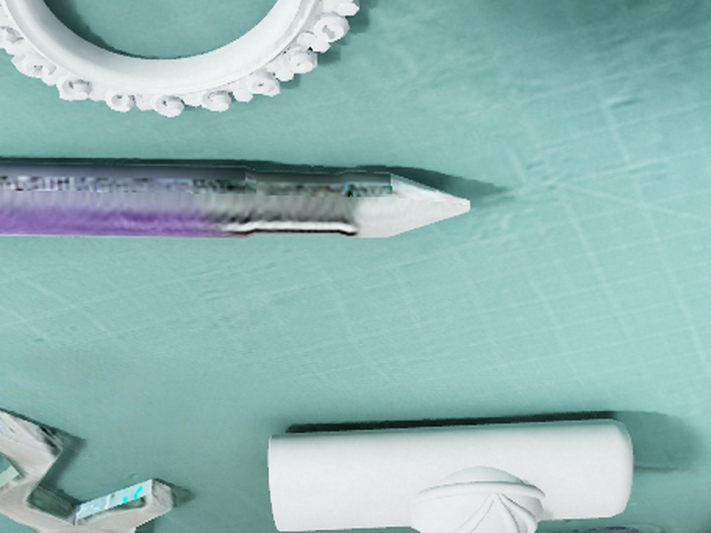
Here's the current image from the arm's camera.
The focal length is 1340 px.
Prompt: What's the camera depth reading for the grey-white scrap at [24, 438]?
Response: 23.9 cm

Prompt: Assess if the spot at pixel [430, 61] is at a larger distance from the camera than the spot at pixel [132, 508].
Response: No

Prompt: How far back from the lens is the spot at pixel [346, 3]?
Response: 14.6 cm

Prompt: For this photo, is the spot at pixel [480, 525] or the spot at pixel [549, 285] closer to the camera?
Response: The spot at pixel [549, 285]

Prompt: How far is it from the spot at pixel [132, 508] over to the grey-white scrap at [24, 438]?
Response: 3.8 cm

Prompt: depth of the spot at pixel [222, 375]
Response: 22.8 cm

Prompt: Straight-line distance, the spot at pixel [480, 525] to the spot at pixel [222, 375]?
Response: 5.3 cm

